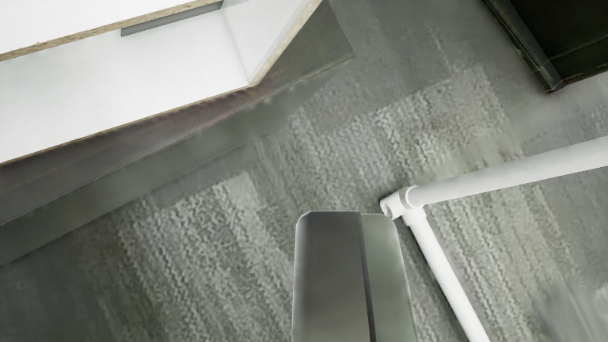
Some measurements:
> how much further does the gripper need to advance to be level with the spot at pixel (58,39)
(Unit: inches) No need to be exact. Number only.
11
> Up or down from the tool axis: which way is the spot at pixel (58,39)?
down
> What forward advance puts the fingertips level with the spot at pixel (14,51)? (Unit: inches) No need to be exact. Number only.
11
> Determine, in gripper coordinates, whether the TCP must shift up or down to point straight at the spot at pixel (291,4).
down
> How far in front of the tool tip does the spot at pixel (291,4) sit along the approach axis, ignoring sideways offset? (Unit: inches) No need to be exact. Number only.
17
